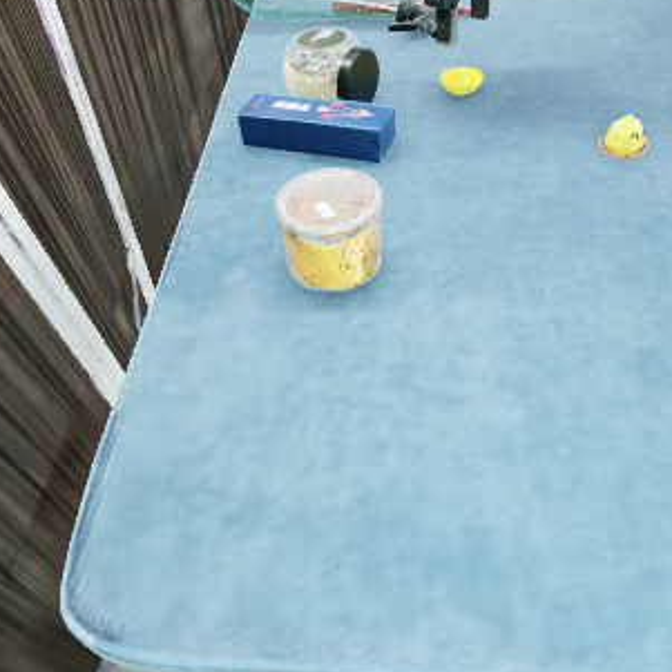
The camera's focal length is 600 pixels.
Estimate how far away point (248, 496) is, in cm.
38.9
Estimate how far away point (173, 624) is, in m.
0.341
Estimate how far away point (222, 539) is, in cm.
37.2
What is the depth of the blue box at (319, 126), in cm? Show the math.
True span ≈ 17.1 cm
Opposite edges: (236, 117), (394, 135)
Span in pixels = sqrt((394 - 236)^2 + (135 - 117)^2) = 159 px
Distance = focal length * true span / span in pixels = 600 * 17.1 / 159 = 64.5 cm
